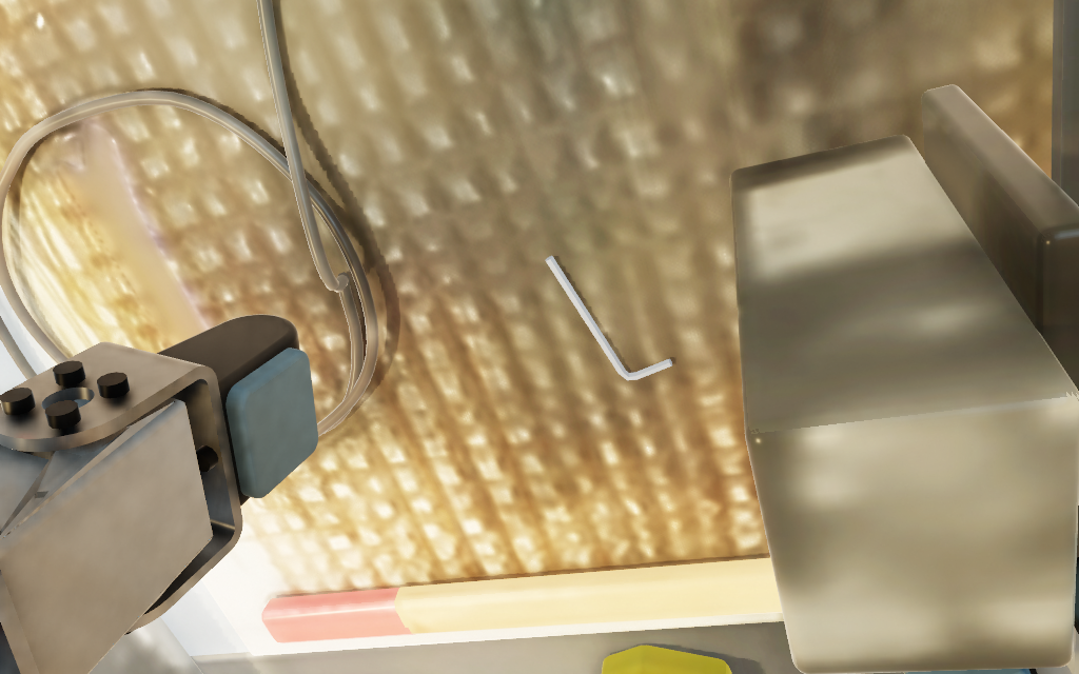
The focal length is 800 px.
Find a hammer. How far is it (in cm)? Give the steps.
Position in the image: (522, 610)
Edge pixels: (519, 578), (522, 627)
Span in pixels = √((522 − 519)² + (627 − 578)²) = 49 px
Real span ≈ 2.3 cm
Depth = focal length × real span / span in pixels = 800 × 2.3 / 49 = 37.6 cm
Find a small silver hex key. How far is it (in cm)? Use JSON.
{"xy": [646, 372], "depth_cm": 29.3}
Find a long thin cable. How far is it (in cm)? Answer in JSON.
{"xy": [280, 98], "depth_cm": 25.9}
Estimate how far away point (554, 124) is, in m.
0.254
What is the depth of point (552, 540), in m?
0.351
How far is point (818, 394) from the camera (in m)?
0.125
